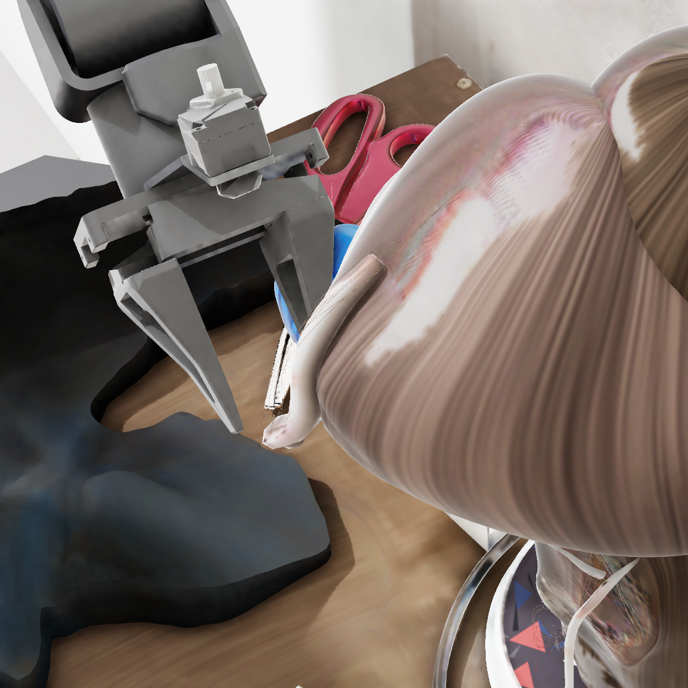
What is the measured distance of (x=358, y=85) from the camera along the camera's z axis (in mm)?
1226

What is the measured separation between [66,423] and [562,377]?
0.428 metres

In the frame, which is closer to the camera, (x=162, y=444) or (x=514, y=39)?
(x=162, y=444)

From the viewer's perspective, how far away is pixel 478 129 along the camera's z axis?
46.3 cm

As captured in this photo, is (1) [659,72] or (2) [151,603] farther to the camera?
(2) [151,603]

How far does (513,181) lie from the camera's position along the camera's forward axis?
448 millimetres

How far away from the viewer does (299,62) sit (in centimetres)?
131.2

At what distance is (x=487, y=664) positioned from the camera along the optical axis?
28.83 inches

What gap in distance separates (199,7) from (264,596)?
0.855 ft

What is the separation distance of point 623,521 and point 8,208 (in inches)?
54.05

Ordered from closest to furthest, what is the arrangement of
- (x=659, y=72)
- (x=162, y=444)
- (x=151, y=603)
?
(x=659, y=72) → (x=151, y=603) → (x=162, y=444)

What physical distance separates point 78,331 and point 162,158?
19.3 cm

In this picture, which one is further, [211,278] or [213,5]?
[211,278]

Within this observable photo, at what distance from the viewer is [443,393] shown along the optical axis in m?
0.449

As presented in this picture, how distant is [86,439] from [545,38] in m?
0.343

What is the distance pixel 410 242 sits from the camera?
0.460m

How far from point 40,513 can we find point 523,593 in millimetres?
215

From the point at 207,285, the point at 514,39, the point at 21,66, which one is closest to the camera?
the point at 207,285

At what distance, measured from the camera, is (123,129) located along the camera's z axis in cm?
68.6

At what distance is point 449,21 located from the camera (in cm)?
104.7

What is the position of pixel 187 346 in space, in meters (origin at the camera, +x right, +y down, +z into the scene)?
(-0.062, 0.001, 0.679)

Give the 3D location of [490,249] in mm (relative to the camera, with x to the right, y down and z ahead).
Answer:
(38, -24, 444)

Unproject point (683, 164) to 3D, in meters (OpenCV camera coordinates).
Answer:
(0.086, -0.045, 0.433)
